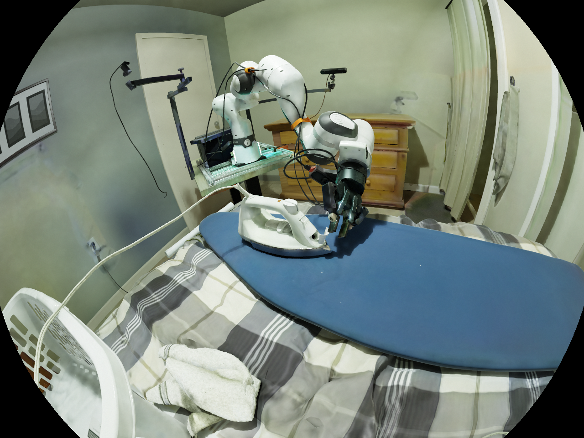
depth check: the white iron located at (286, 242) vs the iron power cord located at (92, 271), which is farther the white iron
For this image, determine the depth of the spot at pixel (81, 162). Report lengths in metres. 0.915 meters
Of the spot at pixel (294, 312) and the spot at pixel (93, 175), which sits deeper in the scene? the spot at pixel (93, 175)
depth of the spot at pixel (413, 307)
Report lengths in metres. 0.316 meters
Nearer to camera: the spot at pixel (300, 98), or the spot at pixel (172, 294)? the spot at pixel (172, 294)
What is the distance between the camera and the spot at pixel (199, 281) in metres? 0.498 meters
